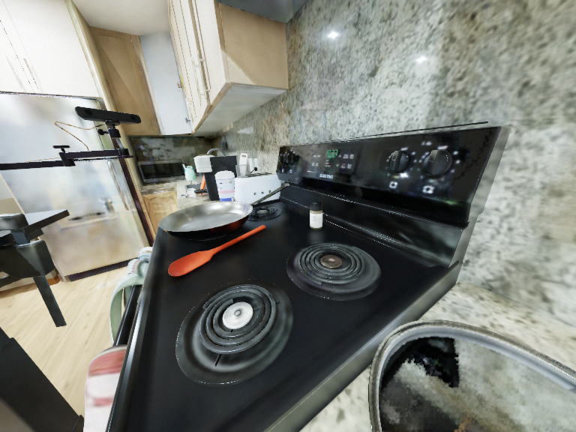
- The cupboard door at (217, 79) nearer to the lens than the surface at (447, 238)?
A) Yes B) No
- B) No
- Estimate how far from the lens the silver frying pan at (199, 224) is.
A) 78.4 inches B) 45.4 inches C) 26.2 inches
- C) 26.2 inches
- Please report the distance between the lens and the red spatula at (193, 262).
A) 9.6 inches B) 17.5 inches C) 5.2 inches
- B) 17.5 inches
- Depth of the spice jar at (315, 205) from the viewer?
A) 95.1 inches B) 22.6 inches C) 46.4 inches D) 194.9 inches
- B) 22.6 inches
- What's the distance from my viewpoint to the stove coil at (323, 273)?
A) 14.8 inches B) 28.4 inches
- A) 14.8 inches
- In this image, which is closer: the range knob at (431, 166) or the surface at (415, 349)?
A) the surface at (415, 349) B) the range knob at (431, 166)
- A) the surface at (415, 349)
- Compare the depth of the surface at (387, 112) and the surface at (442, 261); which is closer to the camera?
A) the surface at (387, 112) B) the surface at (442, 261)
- B) the surface at (442, 261)
